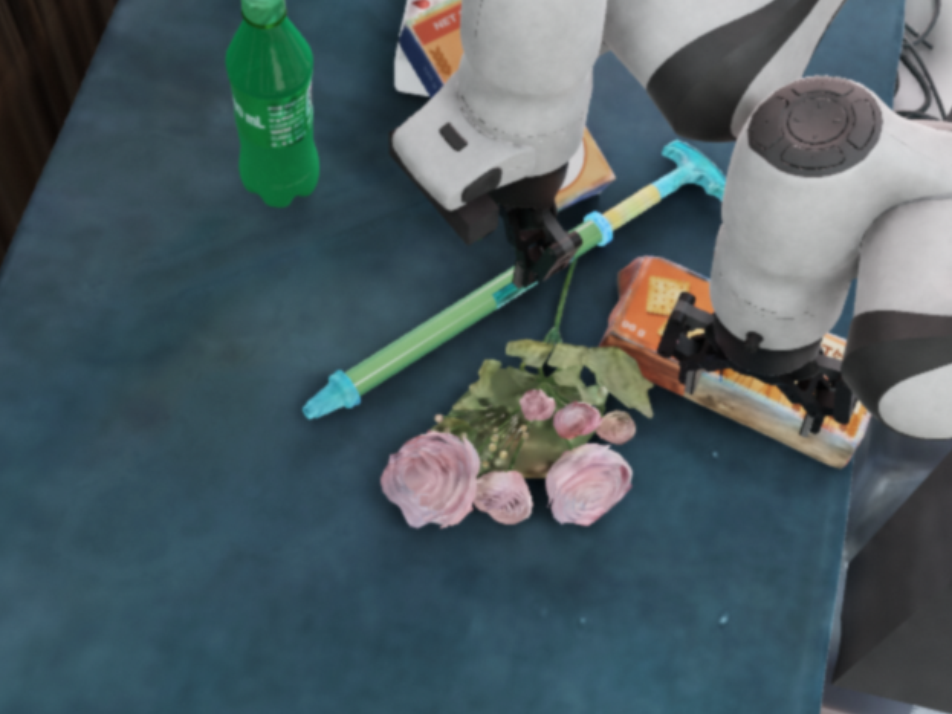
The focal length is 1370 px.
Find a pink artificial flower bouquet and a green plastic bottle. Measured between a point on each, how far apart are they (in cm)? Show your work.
Pink artificial flower bouquet: pixel (503, 438), depth: about 109.4 cm
Green plastic bottle: pixel (277, 107), depth: about 104.4 cm
Gap across the image: about 30.2 cm
Depth gap = 109.4 - 104.4 = 5.0 cm
Straight-line distance = sqrt(gap across the image^2 + depth gap^2) = sqrt(30.2^2 + 5.0^2) = 30.6 cm
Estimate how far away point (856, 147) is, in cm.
73.4
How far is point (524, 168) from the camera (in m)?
0.907
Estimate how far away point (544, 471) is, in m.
1.084
